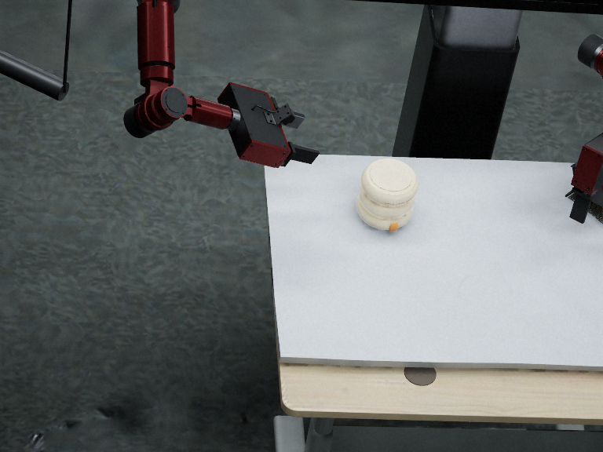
> Could you tell me the width of the cream ringed container? No need to be exact. Write numbers in words.
ten centimetres
